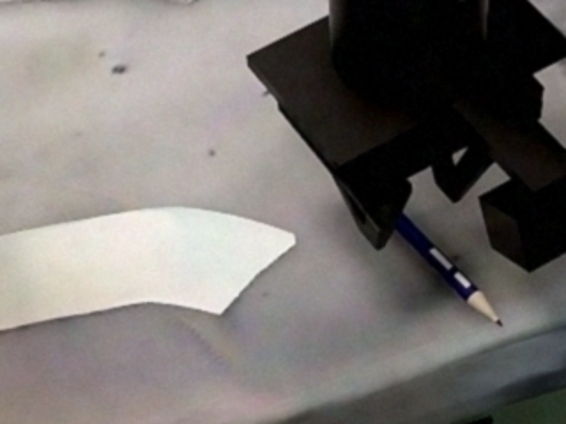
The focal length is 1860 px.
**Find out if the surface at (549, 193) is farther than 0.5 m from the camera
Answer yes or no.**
yes

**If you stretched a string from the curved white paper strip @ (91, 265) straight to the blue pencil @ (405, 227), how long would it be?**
0.136 m

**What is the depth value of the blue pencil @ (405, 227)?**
0.794 m

